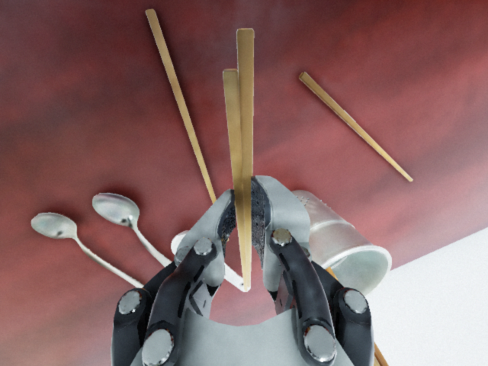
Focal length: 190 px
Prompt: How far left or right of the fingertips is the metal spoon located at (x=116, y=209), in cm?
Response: 13.7 cm left.

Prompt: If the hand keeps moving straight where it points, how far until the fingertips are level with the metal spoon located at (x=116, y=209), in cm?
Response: 4.2 cm.

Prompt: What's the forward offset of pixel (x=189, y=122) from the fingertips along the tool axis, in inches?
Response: 3.0 in.

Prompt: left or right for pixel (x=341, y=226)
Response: Right.

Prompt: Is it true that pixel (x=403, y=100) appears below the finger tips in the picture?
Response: No.

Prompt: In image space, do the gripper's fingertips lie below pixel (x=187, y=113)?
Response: Yes.

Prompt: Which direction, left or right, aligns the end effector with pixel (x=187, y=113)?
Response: Left.

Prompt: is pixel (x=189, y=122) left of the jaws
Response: Yes.

